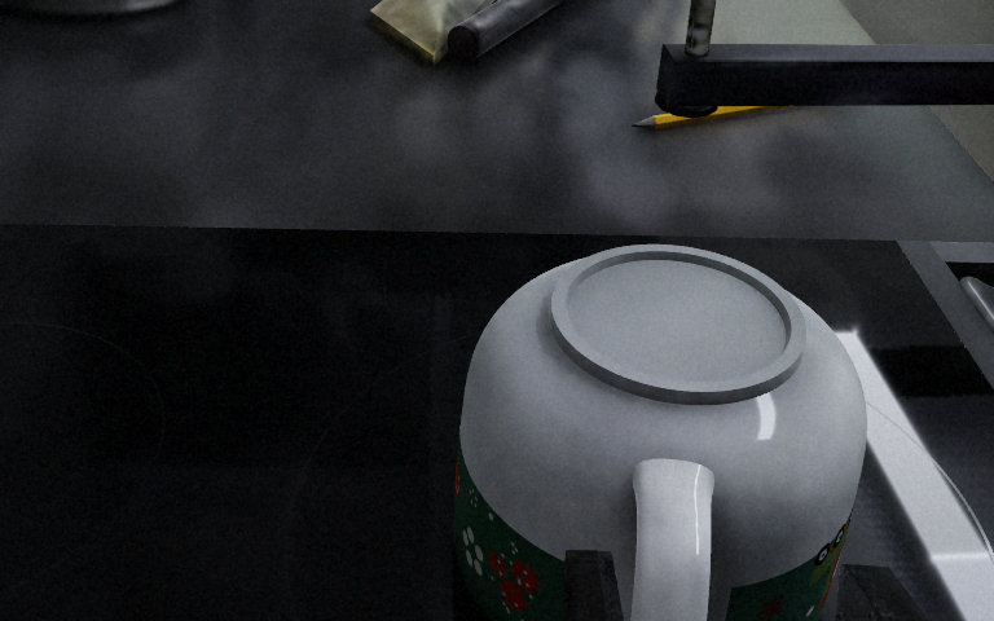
The gap from the gripper tips to the spot at pixel (409,395) is around 9 inches.
Ignoring sideways offset, the spot at pixel (920,580) is ahead of the fingertips along the approach axis by 6 inches.
Measured left/right from the fingertips, the spot at pixel (920,580) sits 4 inches to the right.
Taken left-right from the claw, the spot at pixel (434,176) is located 3 inches to the left.
Counting only the direction the gripper points, the spot at pixel (434,176) is ahead of the jaw tips by 16 inches.
